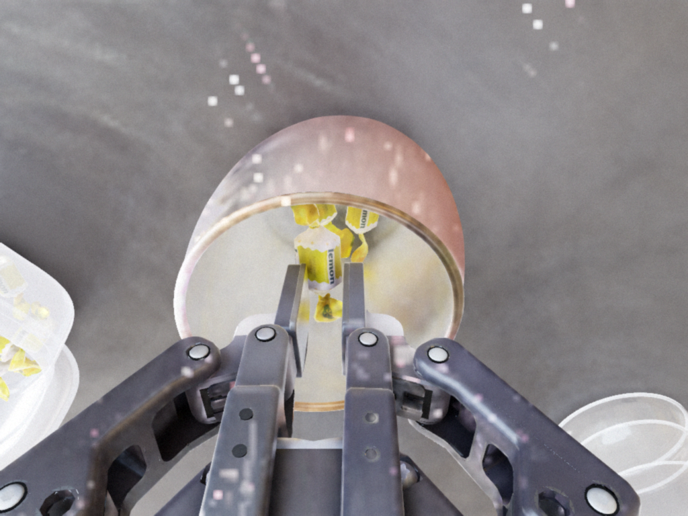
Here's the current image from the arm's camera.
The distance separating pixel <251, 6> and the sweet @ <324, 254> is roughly 4.1 in.
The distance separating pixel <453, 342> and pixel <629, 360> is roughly 9.0 in.
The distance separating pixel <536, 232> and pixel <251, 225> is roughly 5.7 in.
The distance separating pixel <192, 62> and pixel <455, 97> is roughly 4.5 in.
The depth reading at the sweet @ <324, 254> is 6.4 in.
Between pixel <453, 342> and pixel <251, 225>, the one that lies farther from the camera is pixel <251, 225>.
